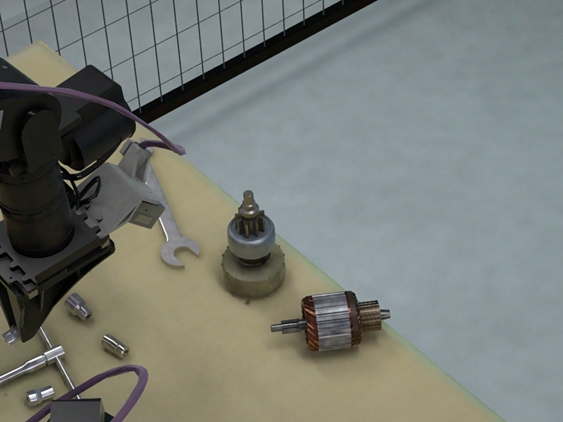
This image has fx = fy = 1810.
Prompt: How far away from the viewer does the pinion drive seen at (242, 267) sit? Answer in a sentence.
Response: The pinion drive seen at (242, 267) lies at roughly 5.6 ft from the camera.

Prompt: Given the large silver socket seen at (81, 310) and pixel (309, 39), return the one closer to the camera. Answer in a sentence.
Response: Of the two, the large silver socket seen at (81, 310) and pixel (309, 39), the one nearest the camera is the large silver socket seen at (81, 310).

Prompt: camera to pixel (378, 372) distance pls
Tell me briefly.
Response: The camera sees pixel (378, 372) at a depth of 5.4 ft.

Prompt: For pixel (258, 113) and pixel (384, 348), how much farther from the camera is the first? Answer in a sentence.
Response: Compared with pixel (384, 348), pixel (258, 113) is farther from the lens by 4.4 ft.

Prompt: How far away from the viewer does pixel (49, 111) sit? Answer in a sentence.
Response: Seen from the camera, pixel (49, 111) lies at a depth of 4.7 ft.

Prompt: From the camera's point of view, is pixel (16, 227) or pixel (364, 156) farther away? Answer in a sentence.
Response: When pixel (364, 156) and pixel (16, 227) are compared by camera distance, the farther is pixel (364, 156).

